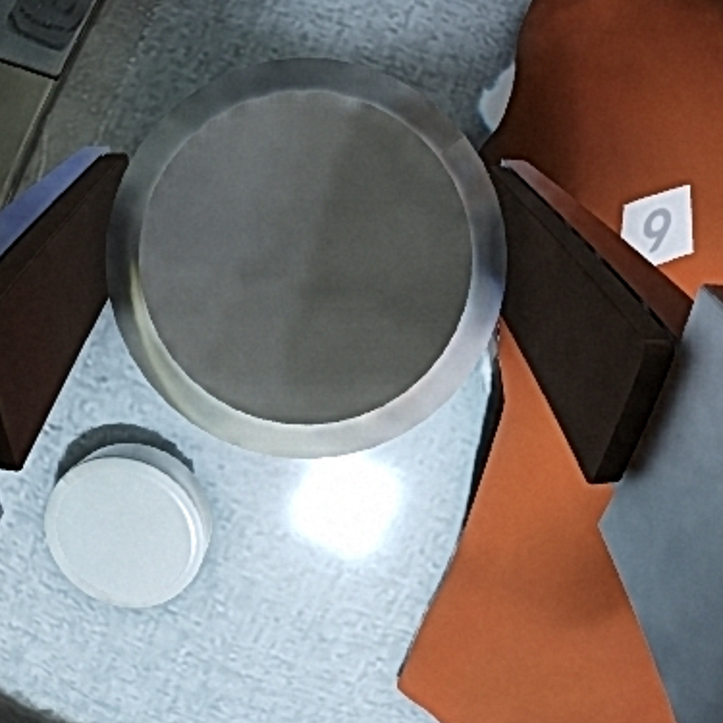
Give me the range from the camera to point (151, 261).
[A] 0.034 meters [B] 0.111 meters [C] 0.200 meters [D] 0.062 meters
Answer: D
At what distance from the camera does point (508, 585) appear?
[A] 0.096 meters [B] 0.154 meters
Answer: B
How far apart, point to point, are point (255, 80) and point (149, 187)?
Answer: 0.018 meters.
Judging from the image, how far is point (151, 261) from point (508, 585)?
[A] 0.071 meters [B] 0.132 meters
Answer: B
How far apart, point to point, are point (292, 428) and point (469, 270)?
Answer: 0.026 meters.
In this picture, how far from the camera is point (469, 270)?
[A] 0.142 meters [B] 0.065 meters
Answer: B
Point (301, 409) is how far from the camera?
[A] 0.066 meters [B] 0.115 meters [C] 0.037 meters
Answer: A
